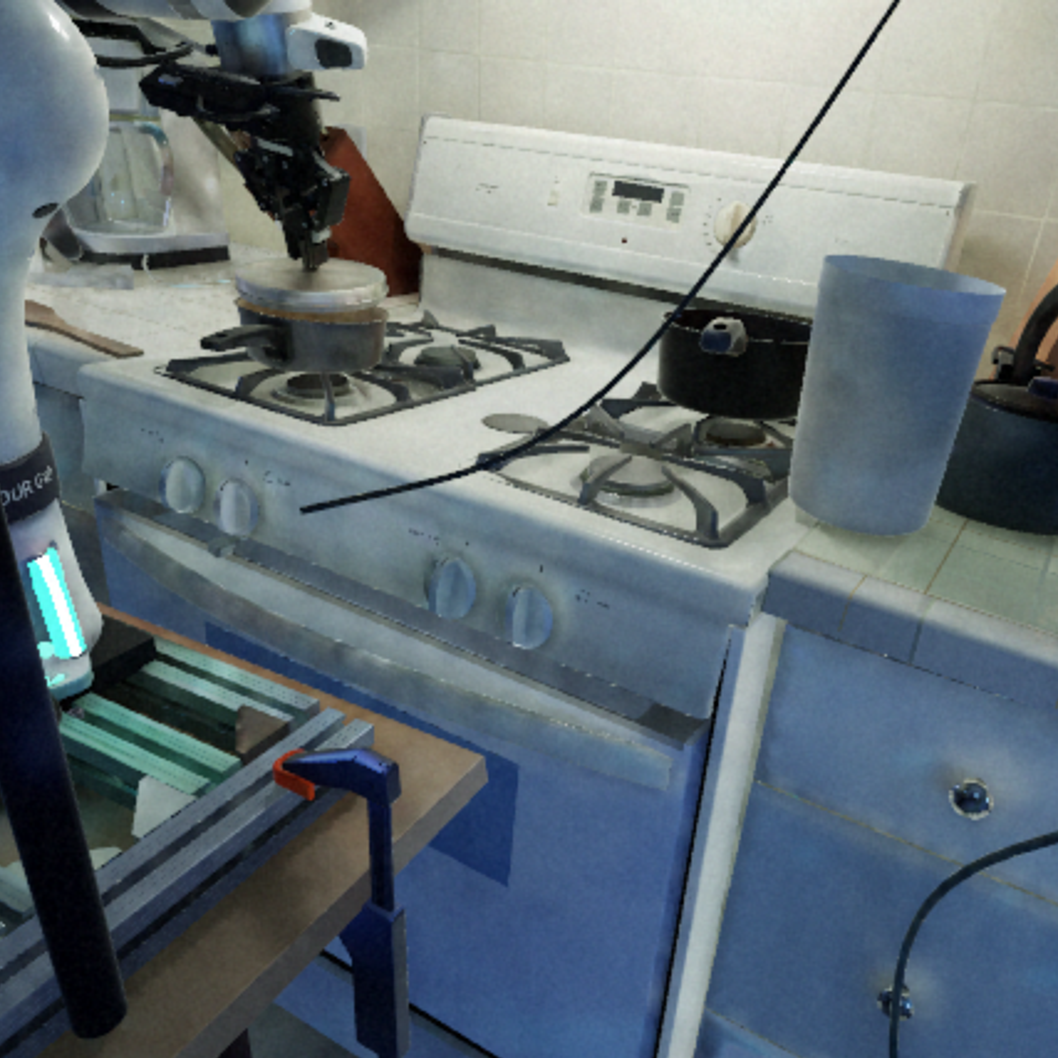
Question: Please report the distance between the lens and the burner grate seen at 685,452. Reply in plain English.
Answer: Approximately 936 millimetres.

Question: Which one is closer to the lens, the silver pot lid or the dark kettle, in this image? Reply in plain English.
Answer: The dark kettle, by the look of it.

Question: how long is the translucent plastic container actually, not in the image
Reply in plain English.
Answer: Around 237 millimetres long.

Question: Judging by the image, how wide do you think the translucent plastic container is? Reply in plain English.
Answer: The translucent plastic container: about 128 millimetres.

Question: What's the camera depth reading for the stove knob seen at 184,491? Reply in plain English.
Answer: Close to 893 millimetres.

Question: I want to know how far the translucent plastic container is from the camera. Reply in plain English.
Answer: Somewhere near 685 millimetres.

